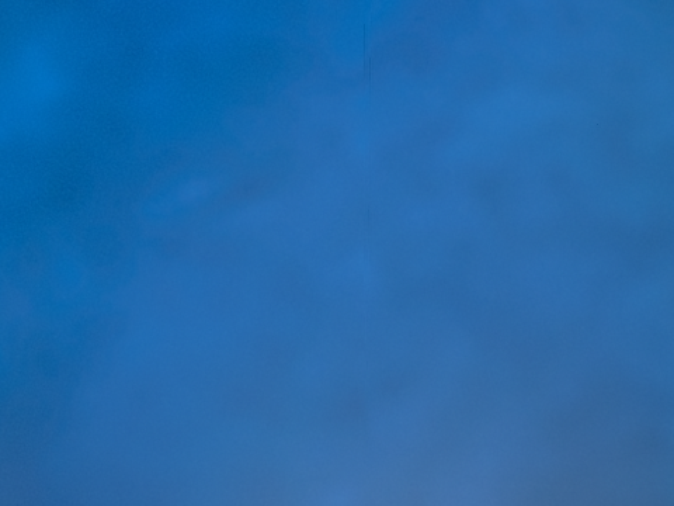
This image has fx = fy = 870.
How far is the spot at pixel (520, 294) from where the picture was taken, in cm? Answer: Approx. 6.9 centimeters
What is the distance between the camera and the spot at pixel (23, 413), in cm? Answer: Approx. 6.8 centimeters
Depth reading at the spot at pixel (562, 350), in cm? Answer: Approx. 6.8 centimeters
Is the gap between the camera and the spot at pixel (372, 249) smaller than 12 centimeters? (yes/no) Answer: Yes
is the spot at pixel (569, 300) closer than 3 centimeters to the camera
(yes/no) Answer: No
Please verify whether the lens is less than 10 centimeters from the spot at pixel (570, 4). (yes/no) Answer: Yes
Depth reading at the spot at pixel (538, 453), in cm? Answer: Approx. 6.6 centimeters
